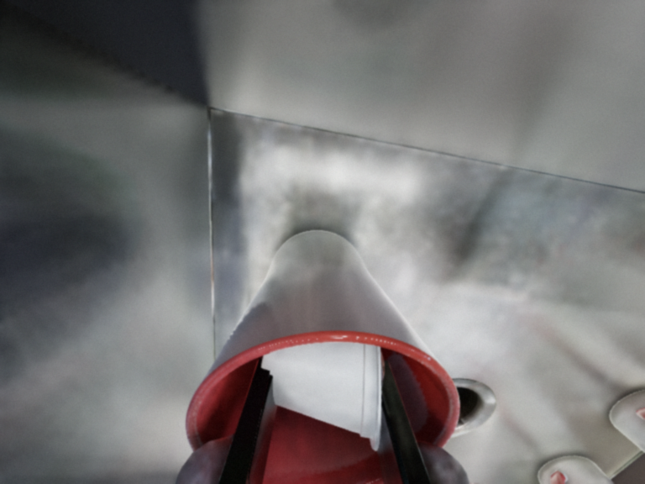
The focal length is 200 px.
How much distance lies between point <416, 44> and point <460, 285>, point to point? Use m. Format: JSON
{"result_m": 0.196}
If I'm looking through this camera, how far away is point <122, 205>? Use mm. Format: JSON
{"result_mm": 78}
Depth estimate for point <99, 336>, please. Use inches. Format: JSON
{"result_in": 3.0}
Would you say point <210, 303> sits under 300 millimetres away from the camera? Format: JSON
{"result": true}
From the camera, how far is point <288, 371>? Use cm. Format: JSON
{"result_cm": 7.4}
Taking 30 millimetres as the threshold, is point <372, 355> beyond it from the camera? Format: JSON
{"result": true}
